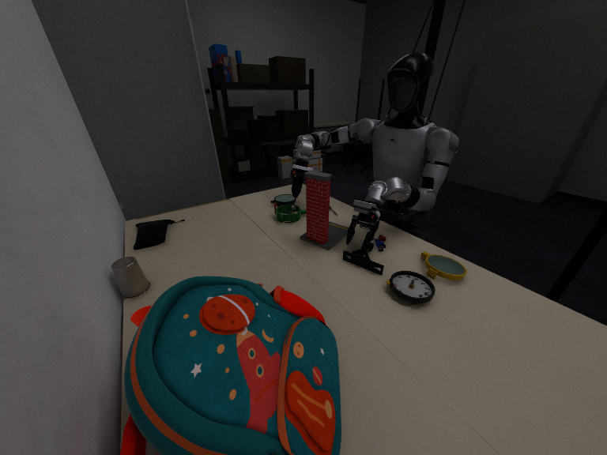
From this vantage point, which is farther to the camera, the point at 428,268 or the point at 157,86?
the point at 157,86

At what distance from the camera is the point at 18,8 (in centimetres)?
51.5

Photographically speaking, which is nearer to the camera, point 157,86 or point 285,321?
point 285,321

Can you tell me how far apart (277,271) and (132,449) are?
421mm

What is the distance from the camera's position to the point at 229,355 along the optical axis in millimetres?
275

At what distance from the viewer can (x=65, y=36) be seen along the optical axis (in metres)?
0.719

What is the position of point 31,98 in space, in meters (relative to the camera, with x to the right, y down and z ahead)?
(-0.495, -0.235, 0.424)

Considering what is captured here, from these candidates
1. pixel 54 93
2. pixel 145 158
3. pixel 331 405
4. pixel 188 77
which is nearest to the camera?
pixel 331 405

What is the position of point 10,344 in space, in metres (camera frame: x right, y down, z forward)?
(-0.259, 0.104, 0.207)

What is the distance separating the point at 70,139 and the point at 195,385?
0.695m

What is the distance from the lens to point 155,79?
1.011 metres

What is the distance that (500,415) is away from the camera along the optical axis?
13.27 inches

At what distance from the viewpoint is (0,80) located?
337mm

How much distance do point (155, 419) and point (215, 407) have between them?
2.00 inches

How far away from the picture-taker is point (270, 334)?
0.330 metres

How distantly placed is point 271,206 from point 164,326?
764mm

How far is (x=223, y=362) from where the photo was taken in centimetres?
26.5
